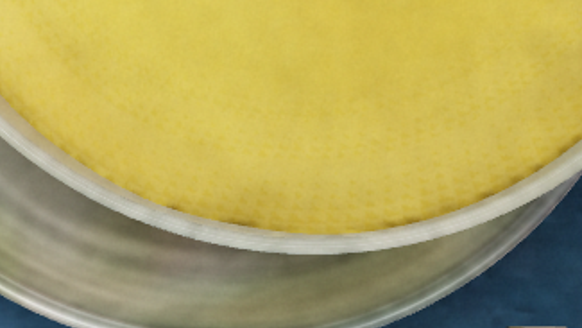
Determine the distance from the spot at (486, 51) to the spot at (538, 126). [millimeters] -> 12 millimeters
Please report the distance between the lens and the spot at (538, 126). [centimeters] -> 17.0 centimeters
